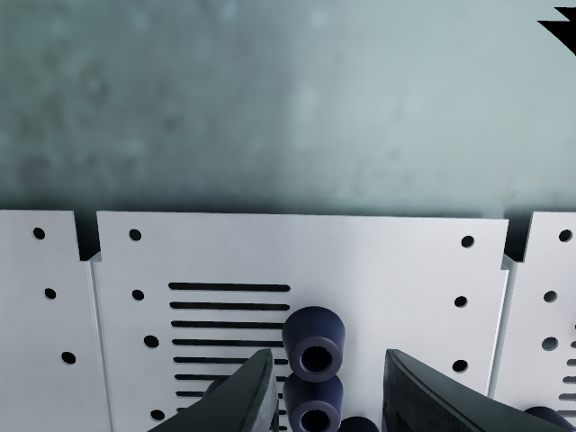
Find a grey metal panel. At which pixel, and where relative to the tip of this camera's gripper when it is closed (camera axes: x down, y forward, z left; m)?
(416,276), offset (-0.021, 0.016, -0.026)

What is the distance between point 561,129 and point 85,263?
0.14m

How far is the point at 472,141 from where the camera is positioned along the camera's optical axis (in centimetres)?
11.5

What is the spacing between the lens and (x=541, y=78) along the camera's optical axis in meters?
0.11

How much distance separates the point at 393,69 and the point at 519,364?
9.3 centimetres

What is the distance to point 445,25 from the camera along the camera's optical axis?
107mm

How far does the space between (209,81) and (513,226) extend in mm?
95

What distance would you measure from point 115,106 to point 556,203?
126mm

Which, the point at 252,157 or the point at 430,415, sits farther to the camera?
the point at 252,157

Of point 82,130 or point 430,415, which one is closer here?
point 430,415

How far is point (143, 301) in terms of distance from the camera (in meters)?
0.12

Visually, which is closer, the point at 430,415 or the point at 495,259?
the point at 430,415

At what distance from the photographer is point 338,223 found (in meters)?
0.11

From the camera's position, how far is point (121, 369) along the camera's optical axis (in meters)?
0.12

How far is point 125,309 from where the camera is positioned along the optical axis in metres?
0.12

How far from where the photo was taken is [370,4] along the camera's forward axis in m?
0.10

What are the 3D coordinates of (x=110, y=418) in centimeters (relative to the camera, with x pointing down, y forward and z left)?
(6.4, 13.1, 5.6)

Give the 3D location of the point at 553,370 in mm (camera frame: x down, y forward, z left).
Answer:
(46, 123, -78)
